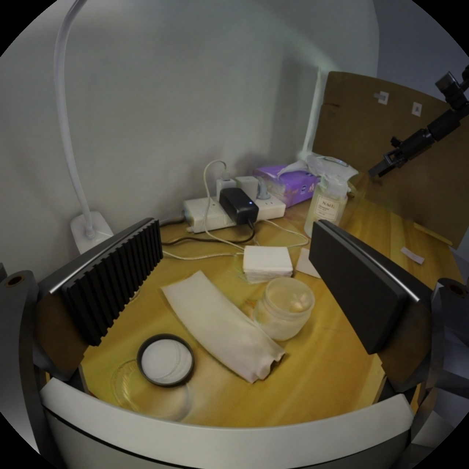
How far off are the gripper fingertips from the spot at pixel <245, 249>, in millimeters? 159
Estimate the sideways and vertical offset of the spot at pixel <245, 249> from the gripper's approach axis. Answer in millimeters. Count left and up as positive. [-10, -71]
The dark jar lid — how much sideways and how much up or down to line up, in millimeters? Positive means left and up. [+63, -120]
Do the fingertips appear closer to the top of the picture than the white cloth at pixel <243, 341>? yes
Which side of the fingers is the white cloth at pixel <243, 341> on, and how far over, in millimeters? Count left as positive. -6
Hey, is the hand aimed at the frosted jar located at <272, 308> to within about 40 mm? no
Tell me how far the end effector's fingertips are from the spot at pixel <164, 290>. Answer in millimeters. 148
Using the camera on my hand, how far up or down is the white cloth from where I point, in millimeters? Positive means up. -107
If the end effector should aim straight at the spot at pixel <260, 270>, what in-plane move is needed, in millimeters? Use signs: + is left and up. [-28, -86]
